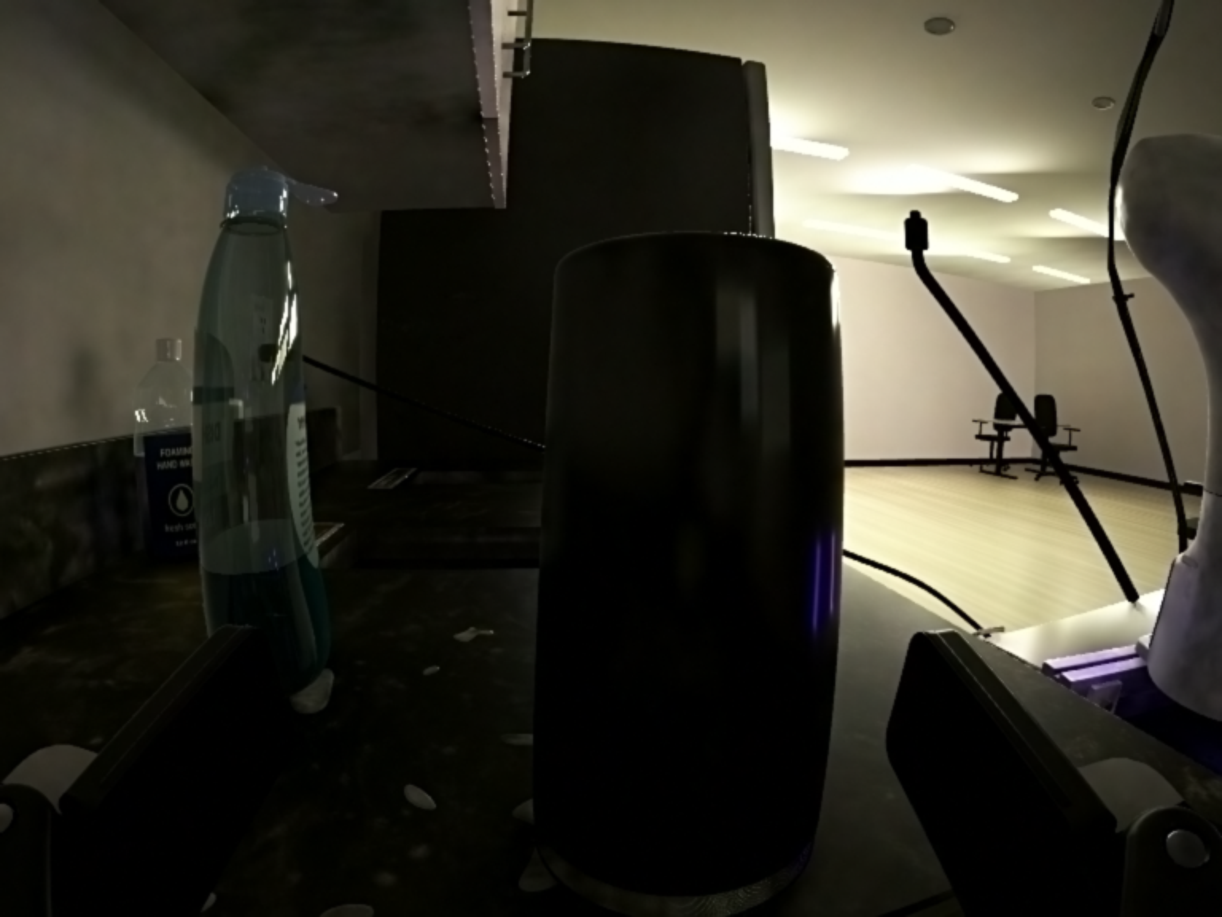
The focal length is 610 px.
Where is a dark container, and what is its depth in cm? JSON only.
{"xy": [657, 341], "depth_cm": 11.4}
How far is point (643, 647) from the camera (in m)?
0.12
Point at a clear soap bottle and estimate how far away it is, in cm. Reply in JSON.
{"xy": [252, 468], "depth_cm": 20.9}
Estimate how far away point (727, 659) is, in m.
0.12
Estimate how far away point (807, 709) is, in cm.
12.4
